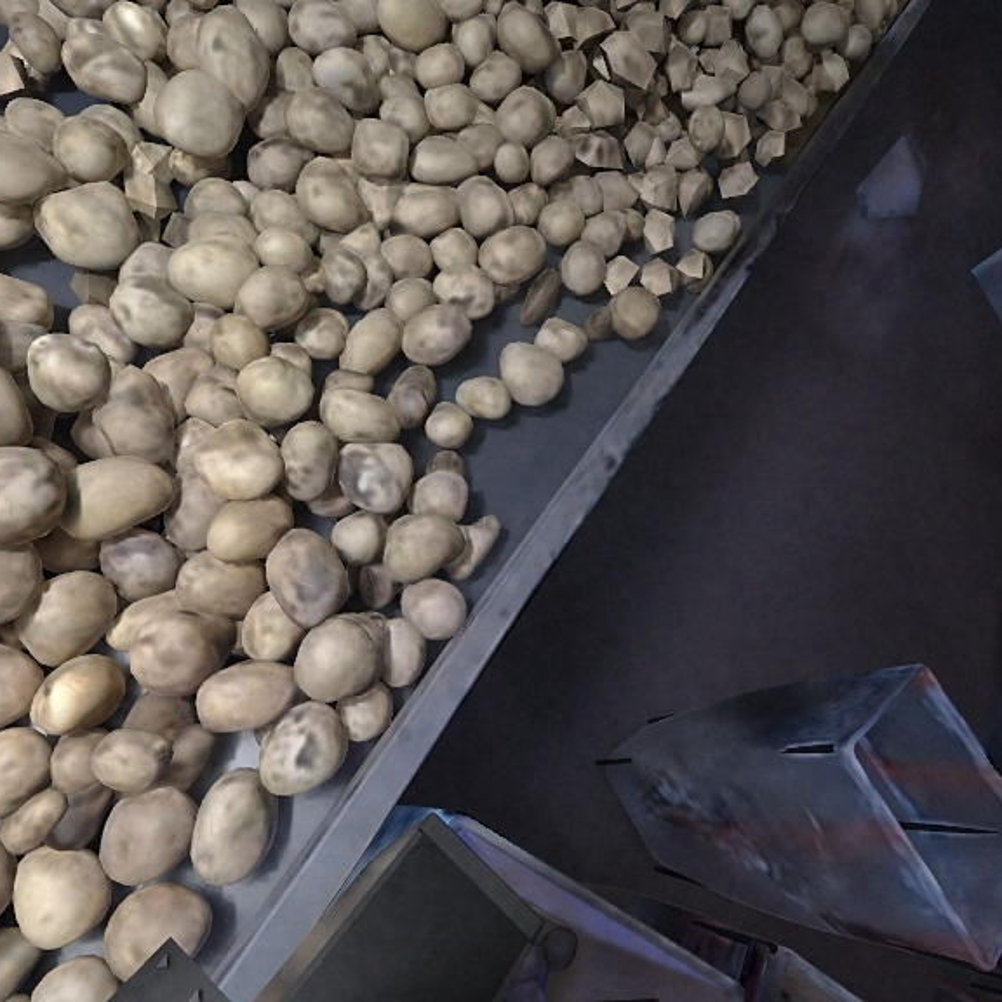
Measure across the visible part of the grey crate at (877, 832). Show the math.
Physical span: about 36.9 cm
Edges: (787, 920), (858, 671)
Apparent span = sqrt((858 - 787)^2 + (920 - 671)^2) = 259 px
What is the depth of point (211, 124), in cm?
47.4
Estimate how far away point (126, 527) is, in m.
0.380
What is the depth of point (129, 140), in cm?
49.6
